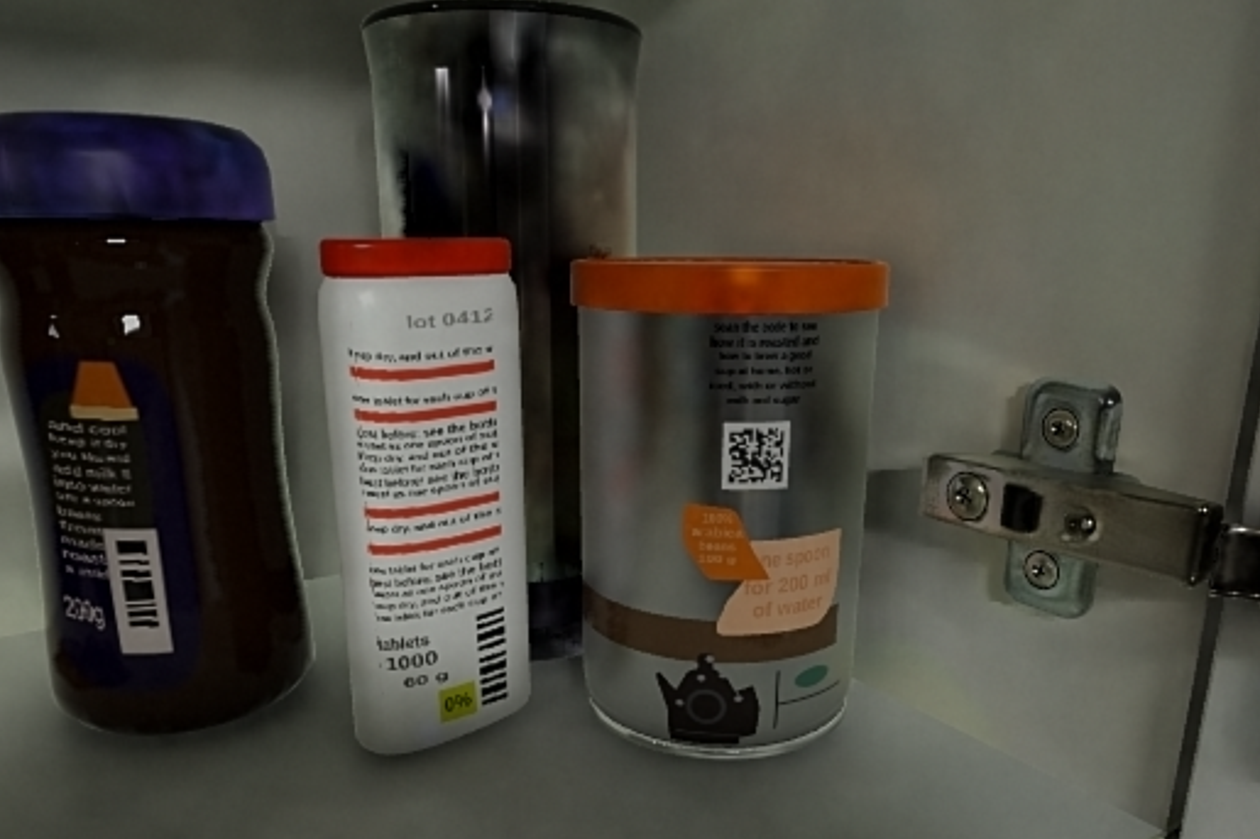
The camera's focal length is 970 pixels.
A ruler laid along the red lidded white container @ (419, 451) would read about 0.12 metres.
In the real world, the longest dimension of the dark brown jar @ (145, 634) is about 0.12 metres.
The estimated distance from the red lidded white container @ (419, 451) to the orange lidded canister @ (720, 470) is 0.07 metres.
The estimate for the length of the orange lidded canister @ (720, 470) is 0.10 metres.
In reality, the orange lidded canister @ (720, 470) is 0.07 metres wide.
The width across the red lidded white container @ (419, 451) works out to 0.05 metres.
